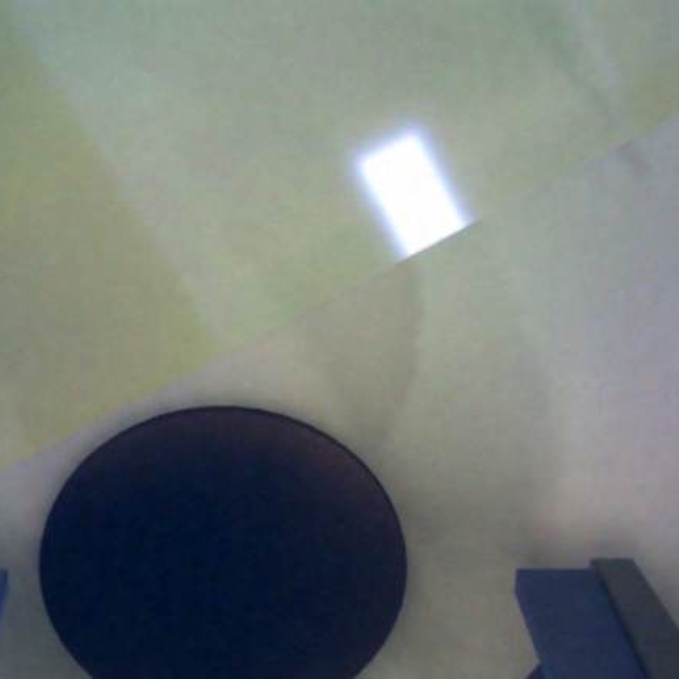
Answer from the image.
- Tell me the sideways distance I'd have to cover to line up with the black round disc at (201,525).
- 6mm left to line up with the black round disc at (201,525).
- How should the jaws travel relative to themselves to get to the surface at (170,417)?
- Head 10mm left, 18mm up and 12mm forward.
- Is the surface at (527,244) on the gripper's right or left side?
- Going by the photo, right.
- Along the approach direction, how far is the black round disc at (201,525) past the fingertips?
- Roughly 12mm.
- How far to the side of the end effector does the surface at (538,333) lie?
- Best guess: 30mm right.
- Forward distance along the gripper's pointing direction, fingertips to the surface at (538,333)?
- Close to 14mm.
